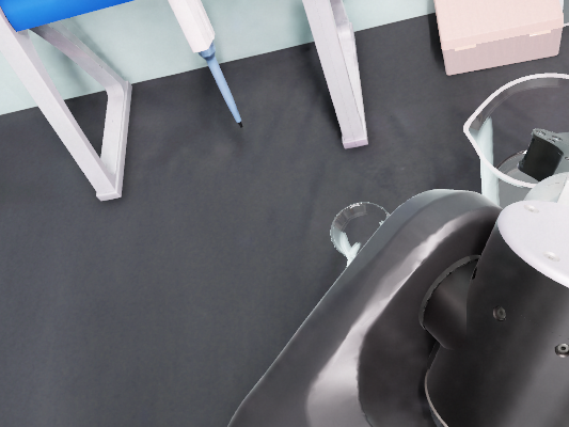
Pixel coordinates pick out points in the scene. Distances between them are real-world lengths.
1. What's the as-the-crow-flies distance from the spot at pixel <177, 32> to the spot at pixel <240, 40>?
73 mm
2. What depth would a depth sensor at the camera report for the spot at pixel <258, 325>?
621 mm
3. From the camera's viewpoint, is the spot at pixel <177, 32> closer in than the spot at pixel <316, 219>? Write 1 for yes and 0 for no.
0
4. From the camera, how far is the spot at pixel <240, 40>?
773 mm
